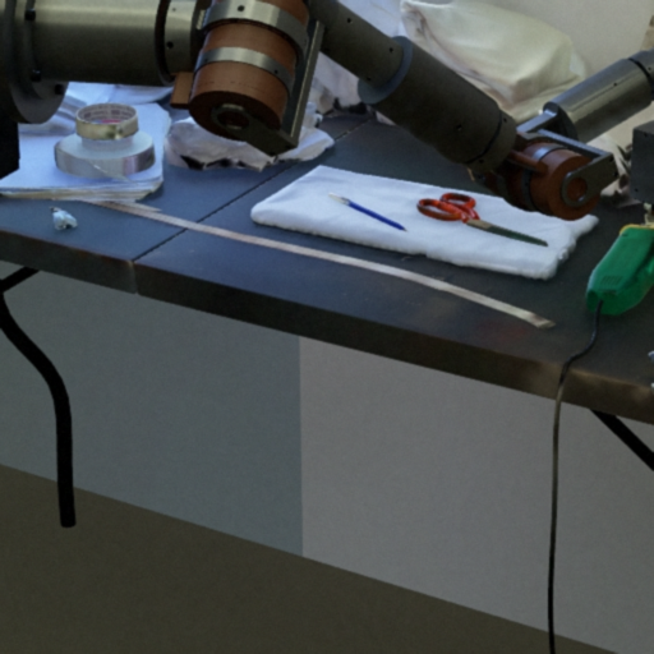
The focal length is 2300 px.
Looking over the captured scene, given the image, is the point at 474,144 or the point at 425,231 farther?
the point at 425,231

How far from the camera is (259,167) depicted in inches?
115.87

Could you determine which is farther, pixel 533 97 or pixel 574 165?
pixel 533 97

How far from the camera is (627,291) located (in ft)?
8.298

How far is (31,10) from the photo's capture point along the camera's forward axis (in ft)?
6.726

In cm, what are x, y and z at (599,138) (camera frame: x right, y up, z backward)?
(33.5, 23.1, -282.0)

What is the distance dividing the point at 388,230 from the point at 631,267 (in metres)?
0.325

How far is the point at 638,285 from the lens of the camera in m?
2.545

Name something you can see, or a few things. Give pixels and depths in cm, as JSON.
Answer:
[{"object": "adhesive tape roll", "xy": [101, 113], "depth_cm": 296.5}, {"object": "orange scissors", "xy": [442, 202], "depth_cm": 279.7}, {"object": "green electric fabric cutter", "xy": [617, 271], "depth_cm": 255.3}, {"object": "long measuring tape", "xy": [144, 211], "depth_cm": 283.5}, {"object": "white elastic roll", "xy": [82, 161], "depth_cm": 289.6}]

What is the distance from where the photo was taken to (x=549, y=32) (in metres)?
3.099

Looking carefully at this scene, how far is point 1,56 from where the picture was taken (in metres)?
2.036

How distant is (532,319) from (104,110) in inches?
28.28

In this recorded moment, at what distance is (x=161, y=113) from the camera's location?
3.126 meters

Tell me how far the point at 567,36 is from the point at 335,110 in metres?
0.333

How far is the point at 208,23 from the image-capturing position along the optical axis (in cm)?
203.0

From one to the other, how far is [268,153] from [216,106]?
7.7 centimetres

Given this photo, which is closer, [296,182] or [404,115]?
[404,115]

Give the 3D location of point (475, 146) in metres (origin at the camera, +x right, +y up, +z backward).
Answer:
(0.143, 0.173, -2.203)
